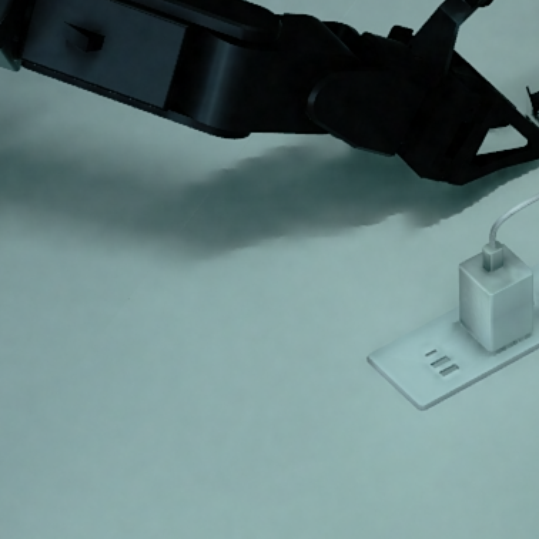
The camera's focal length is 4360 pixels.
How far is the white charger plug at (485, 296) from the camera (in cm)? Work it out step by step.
Actual span ≈ 4.7 cm
Edge pixels: (459, 296), (533, 296)
Apparent span = 533 − 459 = 74 px
Depth = focal length × actual span ÷ apparent span = 4360 × 4.7 ÷ 74 = 276.9 cm
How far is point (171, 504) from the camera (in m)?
2.646
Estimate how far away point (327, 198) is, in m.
2.851
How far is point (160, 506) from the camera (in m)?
2.645
